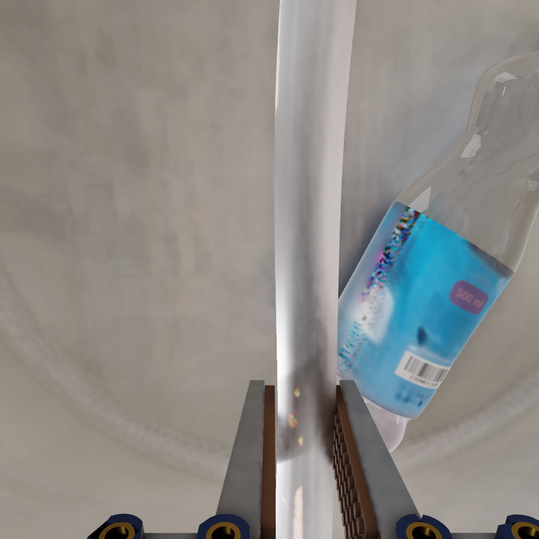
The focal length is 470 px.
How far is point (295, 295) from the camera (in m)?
0.118
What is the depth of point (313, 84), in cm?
10.2
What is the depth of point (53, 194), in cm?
24.2
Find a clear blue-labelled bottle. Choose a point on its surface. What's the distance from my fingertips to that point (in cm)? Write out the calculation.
Where the fingertips would meet: at (301, 416), depth ≈ 14.1 cm
Clear blue-labelled bottle: at (528, 120), depth ≈ 19.1 cm
Ahead = object depth − fingertip depth = 19.1 − 14.1 = 5.0 cm
Right of the fingertips ≈ 9.6 cm
Down from the fingertips ≈ -10.9 cm
Distance = √(ahead² + right² + down²) = √(5.0² + 9.6² + (-10.9)²) = 15.4 cm
